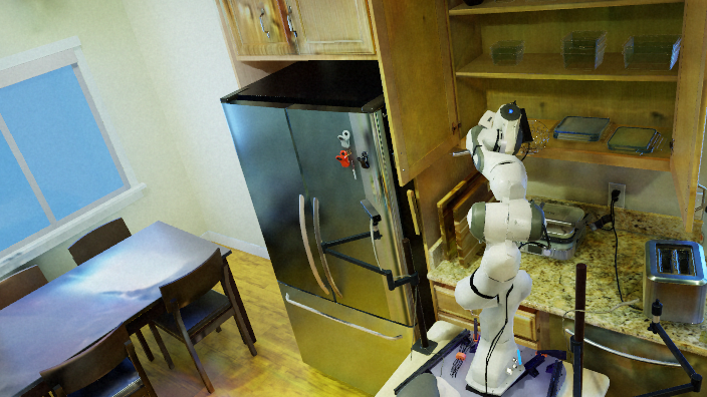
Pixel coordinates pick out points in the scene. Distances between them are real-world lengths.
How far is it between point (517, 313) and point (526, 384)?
1.253 ft

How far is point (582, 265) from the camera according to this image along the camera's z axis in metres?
1.479

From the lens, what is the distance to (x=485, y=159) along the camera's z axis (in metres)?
1.697

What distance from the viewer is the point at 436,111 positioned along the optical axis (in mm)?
2251

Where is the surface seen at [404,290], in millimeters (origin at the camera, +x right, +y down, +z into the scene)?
(224, 406, 2404)

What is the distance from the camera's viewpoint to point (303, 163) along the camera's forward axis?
2385mm

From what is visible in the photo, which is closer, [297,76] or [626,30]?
[626,30]

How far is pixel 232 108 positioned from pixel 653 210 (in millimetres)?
1922

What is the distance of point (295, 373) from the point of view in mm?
3317

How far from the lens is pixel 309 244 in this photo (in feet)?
8.711

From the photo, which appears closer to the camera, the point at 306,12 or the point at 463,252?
the point at 306,12

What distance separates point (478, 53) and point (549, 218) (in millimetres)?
798

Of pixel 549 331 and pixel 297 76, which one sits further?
pixel 297 76

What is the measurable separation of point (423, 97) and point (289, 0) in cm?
68.1

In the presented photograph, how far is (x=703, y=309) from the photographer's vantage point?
1.874 m

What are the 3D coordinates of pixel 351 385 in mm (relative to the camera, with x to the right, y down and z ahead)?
(-9, 1062, 3082)

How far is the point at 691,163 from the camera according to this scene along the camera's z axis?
1.513 meters
